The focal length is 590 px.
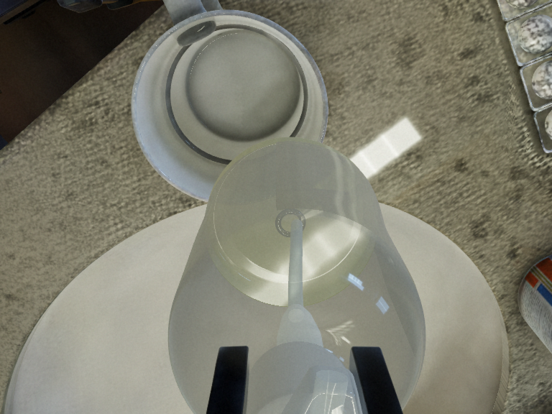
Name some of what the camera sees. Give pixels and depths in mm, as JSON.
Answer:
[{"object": "translucent pump bottle", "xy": [262, 261], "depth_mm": 144}]

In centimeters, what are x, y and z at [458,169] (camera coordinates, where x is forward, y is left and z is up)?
(39.2, -12.2, 2.5)

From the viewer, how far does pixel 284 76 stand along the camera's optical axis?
1.164ft

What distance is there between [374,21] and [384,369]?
0.28 meters

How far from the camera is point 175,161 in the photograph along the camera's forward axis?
303 mm

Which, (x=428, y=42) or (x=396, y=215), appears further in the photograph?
(x=396, y=215)

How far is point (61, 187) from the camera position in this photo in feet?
1.31

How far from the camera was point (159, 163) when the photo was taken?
11.27 inches

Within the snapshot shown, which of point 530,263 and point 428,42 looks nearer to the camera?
point 428,42

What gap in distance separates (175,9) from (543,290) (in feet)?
0.95

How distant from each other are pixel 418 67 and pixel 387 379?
0.28m

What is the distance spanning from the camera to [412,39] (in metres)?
0.36

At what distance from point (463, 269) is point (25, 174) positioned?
34.5 centimetres

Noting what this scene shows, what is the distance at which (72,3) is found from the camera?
315 mm

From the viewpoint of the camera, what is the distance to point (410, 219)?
47.8 centimetres

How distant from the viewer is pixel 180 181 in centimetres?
28.9

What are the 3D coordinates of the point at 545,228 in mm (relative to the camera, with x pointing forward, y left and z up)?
(404, -185, -15)
